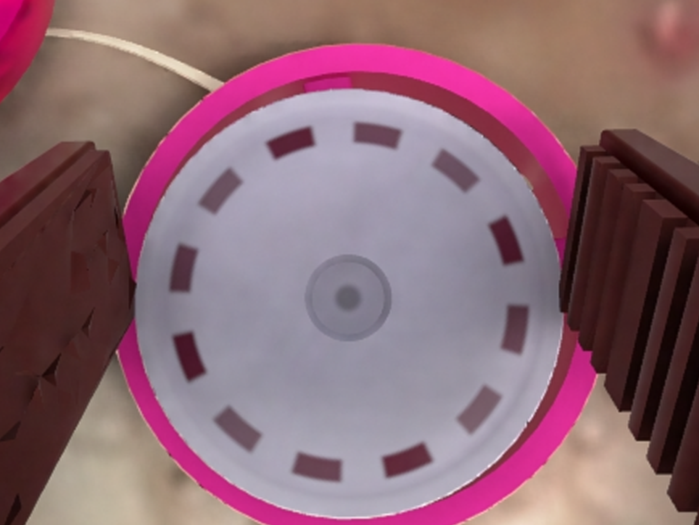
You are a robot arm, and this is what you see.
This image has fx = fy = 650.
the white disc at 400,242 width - 51 mm
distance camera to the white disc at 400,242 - 75 mm
